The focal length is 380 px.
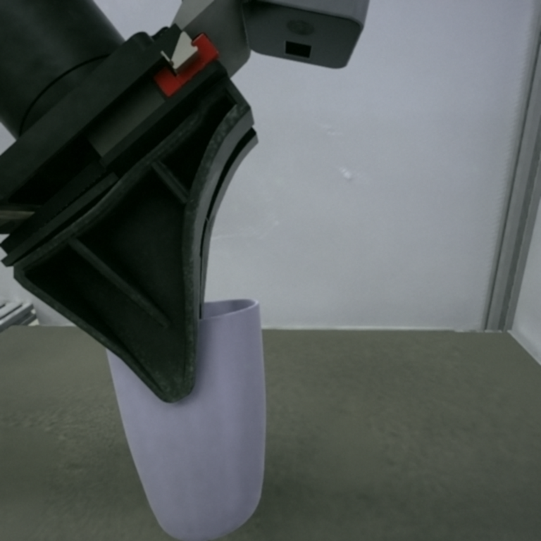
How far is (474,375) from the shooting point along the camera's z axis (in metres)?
0.41

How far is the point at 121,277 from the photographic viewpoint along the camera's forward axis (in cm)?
13.9

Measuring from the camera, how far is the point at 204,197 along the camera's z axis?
136 millimetres

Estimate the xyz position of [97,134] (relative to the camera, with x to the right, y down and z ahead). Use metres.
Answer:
(-0.055, -0.043, 0.120)

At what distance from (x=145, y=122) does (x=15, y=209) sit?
0.175ft

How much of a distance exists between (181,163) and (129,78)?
0.04m

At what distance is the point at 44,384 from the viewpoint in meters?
0.43

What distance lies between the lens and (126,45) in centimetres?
11.2

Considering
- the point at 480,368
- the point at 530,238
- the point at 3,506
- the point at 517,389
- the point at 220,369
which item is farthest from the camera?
the point at 530,238

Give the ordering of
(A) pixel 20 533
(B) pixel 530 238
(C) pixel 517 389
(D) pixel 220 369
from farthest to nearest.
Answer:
(B) pixel 530 238 > (C) pixel 517 389 > (A) pixel 20 533 > (D) pixel 220 369

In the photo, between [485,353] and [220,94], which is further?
[485,353]

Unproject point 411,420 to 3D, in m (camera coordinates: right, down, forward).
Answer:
(0.134, 0.143, 0.356)

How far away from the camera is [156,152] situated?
12.4 cm

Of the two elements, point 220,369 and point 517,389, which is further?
point 517,389

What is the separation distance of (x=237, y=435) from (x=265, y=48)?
16.6 centimetres

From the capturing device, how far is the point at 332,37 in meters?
0.13

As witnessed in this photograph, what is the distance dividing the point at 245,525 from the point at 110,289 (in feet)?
0.71

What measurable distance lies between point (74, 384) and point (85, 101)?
0.40 metres

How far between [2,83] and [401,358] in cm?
44.0

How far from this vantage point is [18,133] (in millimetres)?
132

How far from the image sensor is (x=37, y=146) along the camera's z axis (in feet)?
0.38

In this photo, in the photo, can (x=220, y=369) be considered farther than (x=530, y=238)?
No

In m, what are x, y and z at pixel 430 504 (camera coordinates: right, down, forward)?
(0.118, 0.173, 0.278)
